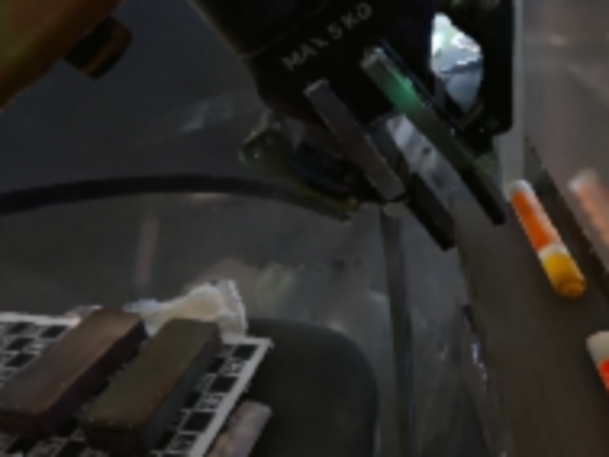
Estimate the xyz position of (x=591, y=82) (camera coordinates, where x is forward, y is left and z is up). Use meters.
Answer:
(0.254, -0.158, 0.080)

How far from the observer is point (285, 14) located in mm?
174

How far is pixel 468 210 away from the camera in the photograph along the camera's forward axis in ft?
1.236

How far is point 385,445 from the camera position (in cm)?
122.1

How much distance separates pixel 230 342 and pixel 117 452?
0.130 m

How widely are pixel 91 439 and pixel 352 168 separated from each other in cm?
30.3

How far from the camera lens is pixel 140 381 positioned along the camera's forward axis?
0.452 meters

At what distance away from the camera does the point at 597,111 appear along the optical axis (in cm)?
25.0

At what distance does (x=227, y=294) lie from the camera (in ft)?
1.936

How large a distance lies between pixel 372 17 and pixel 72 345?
0.423m

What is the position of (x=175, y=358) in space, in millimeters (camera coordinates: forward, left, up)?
(470, 96, -108)

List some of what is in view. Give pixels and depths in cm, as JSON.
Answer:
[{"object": "orange marker", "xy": [542, 236], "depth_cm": 30.8}, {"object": "whiteboard eraser", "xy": [62, 397], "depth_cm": 45.7}]

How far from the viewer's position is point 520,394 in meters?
0.241

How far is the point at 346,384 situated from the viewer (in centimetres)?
45.1
